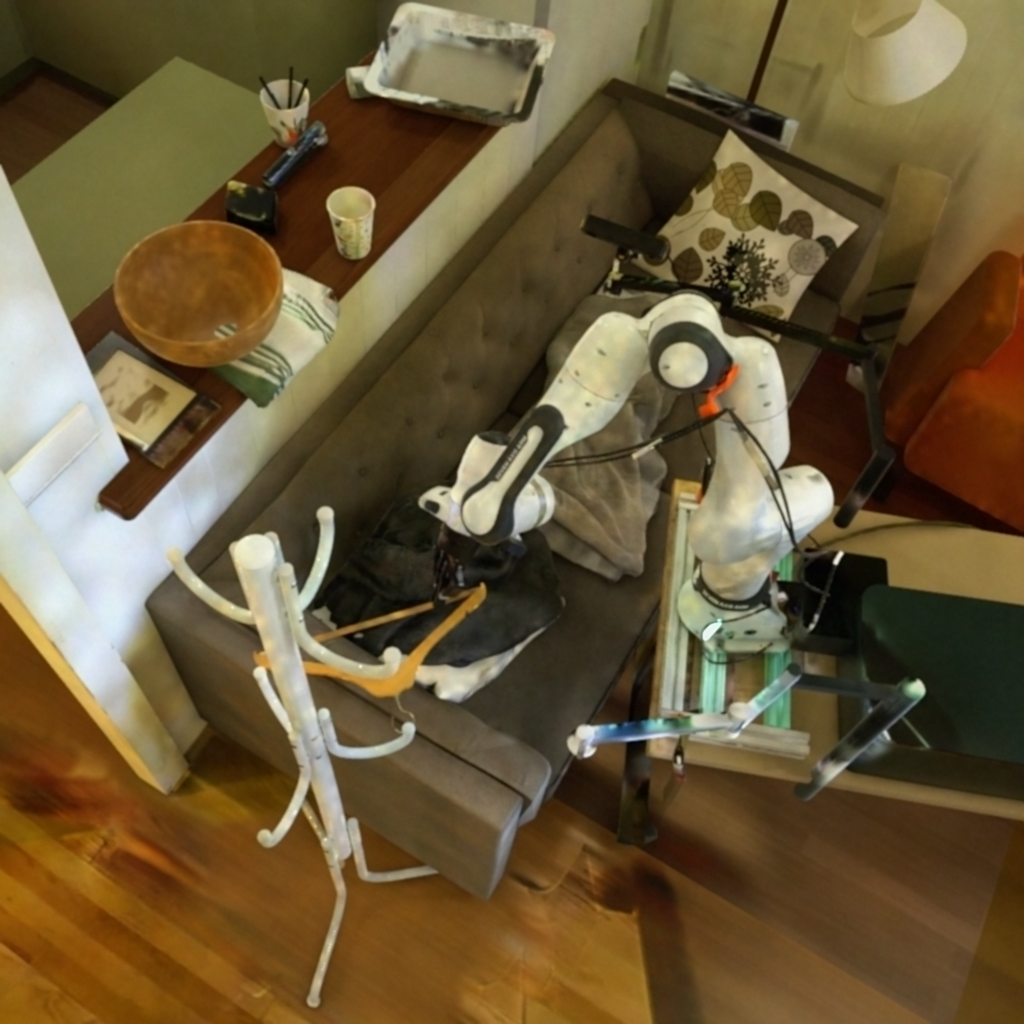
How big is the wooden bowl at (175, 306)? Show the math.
Actual size ≈ 28.0 cm
Edge pixels: (114, 294), (283, 294)
Size in pixels = 283 - 114 = 169 px
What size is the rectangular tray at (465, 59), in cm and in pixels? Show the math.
Actual size ≈ 35.4 cm
Edge pixels: (380, 48), (541, 82)
Size in pixels = sqrt((541 - 380)^2 + (82 - 48)^2) = 165 px
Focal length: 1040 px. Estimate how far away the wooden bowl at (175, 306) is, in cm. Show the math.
Distance = focal length * actual size / size in pixels = 1040 * 28.0 / 169 = 172.3 cm
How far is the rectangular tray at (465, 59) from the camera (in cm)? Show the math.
Distance = focal length * actual size / size in pixels = 1040 * 35.4 / 165 = 223.1 cm
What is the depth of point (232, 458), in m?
2.033
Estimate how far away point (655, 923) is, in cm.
241.4
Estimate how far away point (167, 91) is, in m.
2.425
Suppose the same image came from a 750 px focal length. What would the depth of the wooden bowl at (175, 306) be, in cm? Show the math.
Distance = focal length * actual size / size in pixels = 750 * 28.0 / 169 = 124.3 cm
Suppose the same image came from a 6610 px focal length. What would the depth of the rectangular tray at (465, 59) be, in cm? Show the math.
Distance = focal length * actual size / size in pixels = 6610 * 35.4 / 165 = 1418.1 cm
